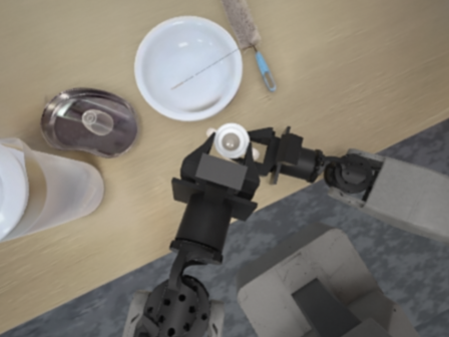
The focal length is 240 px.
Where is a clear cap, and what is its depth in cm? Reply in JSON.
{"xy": [102, 124], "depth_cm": 46.3}
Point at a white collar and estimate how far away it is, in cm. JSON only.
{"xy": [232, 128], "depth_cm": 33.7}
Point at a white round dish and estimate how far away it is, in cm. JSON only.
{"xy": [163, 62], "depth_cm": 49.7}
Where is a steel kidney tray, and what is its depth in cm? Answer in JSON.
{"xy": [67, 129], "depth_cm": 49.2}
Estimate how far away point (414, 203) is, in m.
0.357
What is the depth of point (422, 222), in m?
0.348
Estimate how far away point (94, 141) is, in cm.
49.2
